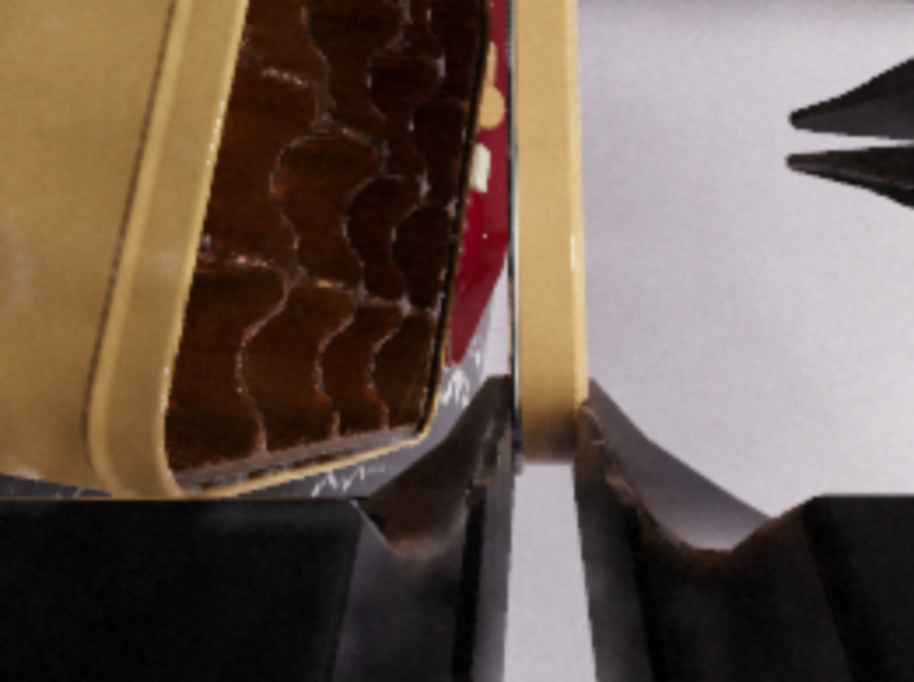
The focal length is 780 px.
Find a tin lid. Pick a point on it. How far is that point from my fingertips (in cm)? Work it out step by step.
Where the fingertips would meet: at (543, 370), depth ≈ 14.6 cm
Tin lid: at (537, 197), depth ≈ 13.1 cm
Ahead = object depth − fingertip depth = 13.1 − 14.6 = -1.5 cm
Right of the fingertips ≈ -0.1 cm
Down from the fingertips ≈ -3.2 cm
Straight-line distance = √(ahead² + right² + down²) = √((-1.5)² + (-0.1)² + (-3.2)²) = 3.5 cm
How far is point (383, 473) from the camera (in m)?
0.433
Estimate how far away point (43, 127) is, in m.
0.142
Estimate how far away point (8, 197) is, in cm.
14.0
